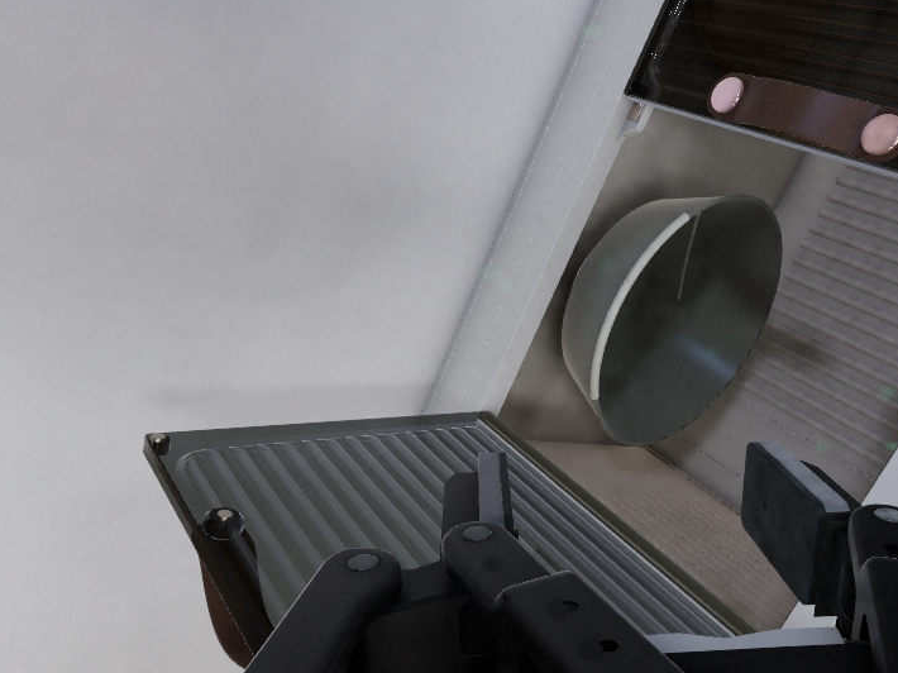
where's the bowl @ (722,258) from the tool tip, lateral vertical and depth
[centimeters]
right: 14.2cm, up: 1.3cm, forward: 35.1cm
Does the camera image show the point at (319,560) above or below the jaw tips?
below
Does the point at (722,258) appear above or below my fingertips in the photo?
above
